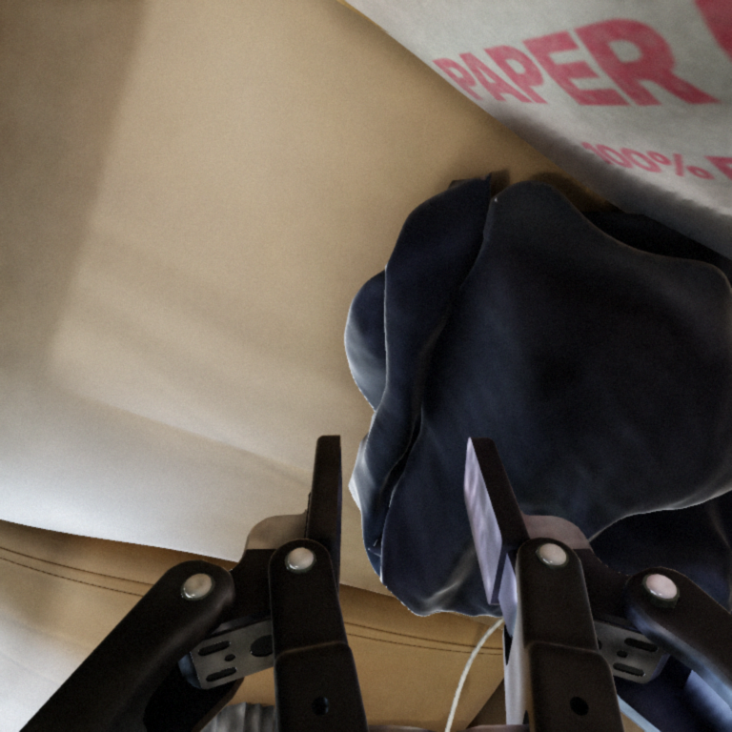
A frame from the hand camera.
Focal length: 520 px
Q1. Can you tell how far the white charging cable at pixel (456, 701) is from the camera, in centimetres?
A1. 38.5 cm.

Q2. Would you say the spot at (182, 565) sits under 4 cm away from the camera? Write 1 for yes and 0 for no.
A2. 0

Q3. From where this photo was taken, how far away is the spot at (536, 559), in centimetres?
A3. 9.8 cm.

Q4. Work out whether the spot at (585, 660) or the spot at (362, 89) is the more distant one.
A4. The spot at (362, 89).

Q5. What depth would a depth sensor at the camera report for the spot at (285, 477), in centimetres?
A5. 28.7 cm.

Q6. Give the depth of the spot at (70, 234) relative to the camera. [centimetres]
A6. 23.4 cm.

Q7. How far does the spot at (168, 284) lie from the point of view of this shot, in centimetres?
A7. 23.8 cm.

